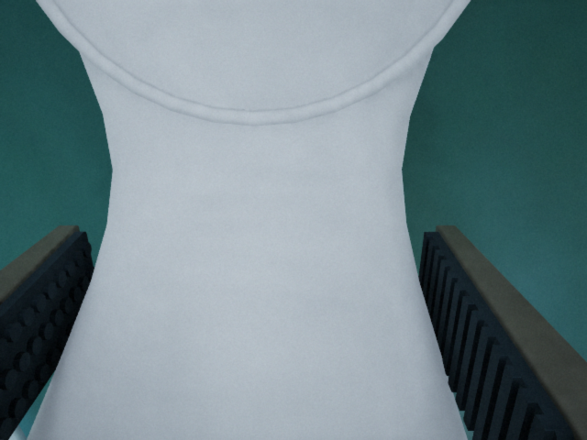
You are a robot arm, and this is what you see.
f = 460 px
Judge whether the surface at (x=216, y=4) lies more than 2 inches away from the camera. Answer yes or no.
Answer:
Yes
What's the z-distance of the surface at (x=188, y=272) from the camera?
Answer:
3.4 inches
depth of the surface at (x=458, y=430)
Answer:
3.1 inches
What's the range from the camera to the surface at (x=419, y=55)?
Answer:
3.4 inches
distance from camera to the surface at (x=278, y=217)?
Answer:
3.6 inches
Please compute the straight-line distance between the surface at (x=458, y=430) and the surface at (x=188, y=272).
Answer:
2.2 inches
Compute the depth of the surface at (x=155, y=203) in camera coordinates.
Answer:
3.6 inches
